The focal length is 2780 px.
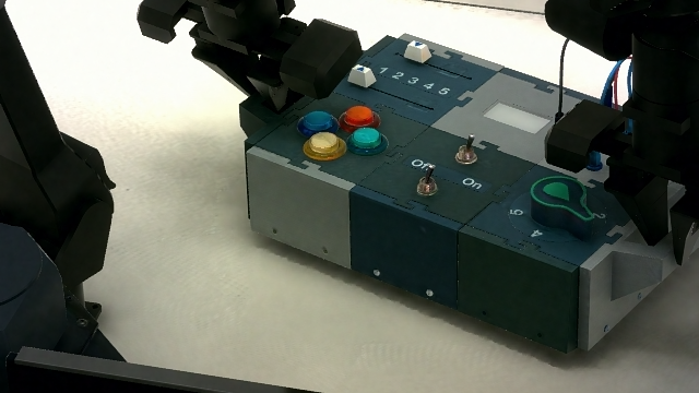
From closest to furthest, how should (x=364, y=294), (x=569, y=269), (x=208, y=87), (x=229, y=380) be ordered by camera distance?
(x=229, y=380) < (x=569, y=269) < (x=364, y=294) < (x=208, y=87)

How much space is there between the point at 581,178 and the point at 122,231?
38.2 centimetres

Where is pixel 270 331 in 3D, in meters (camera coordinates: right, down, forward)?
(-0.061, 0.104, 2.135)

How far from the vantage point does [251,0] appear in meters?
2.147

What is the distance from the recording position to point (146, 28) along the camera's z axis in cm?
223.0

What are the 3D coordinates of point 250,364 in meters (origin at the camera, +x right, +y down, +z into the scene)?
(-0.075, 0.127, 2.102)

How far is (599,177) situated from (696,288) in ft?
0.392

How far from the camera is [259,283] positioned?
2187 mm

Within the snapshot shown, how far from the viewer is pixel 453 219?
209.6 cm

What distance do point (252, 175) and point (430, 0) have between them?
0.417 metres

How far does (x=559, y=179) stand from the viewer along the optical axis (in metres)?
2.102

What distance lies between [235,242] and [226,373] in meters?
0.171

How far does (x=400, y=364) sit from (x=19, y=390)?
0.405m

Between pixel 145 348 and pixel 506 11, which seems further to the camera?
pixel 506 11

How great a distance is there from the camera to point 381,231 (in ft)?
7.000

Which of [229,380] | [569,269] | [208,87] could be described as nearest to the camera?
[229,380]

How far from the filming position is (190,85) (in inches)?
95.83

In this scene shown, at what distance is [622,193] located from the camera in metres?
2.029

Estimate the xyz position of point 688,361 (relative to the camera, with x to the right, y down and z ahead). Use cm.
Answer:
(25.5, 12.4, 208.9)

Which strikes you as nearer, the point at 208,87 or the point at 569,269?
the point at 569,269

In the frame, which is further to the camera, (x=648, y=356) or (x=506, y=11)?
(x=506, y=11)

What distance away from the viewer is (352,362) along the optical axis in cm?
209.9

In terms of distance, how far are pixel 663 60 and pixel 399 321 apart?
1.083ft
